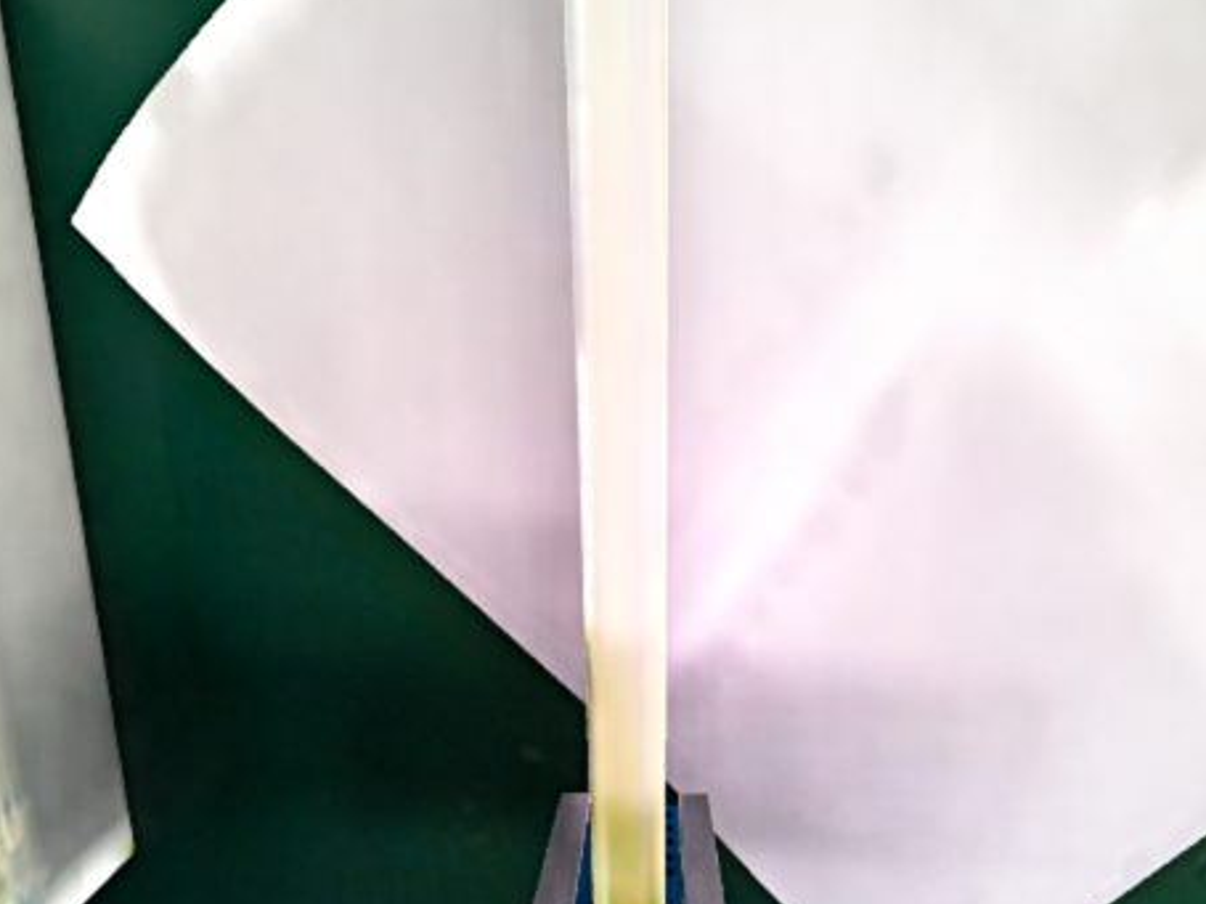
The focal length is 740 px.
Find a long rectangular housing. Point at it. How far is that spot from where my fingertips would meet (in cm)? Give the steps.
Where the fingertips would meet: at (635, 844), depth: about 15.2 cm
Long rectangular housing: at (626, 711), depth: about 10.7 cm
Forward = object depth - fingertip depth = 10.7 - 15.2 = -4.5 cm
Right of the fingertips: about 0.0 cm
Down from the fingertips: about -3.7 cm
Total distance = sqrt(forward^2 + right^2 + down^2) = sqrt((-4.5)^2 + 0.0^2 + (-3.7)^2) = 5.8 cm
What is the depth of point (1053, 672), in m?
0.166
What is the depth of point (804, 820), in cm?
17.7
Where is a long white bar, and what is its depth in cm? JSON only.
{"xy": [3, 640], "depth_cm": 14.1}
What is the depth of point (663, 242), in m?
0.091
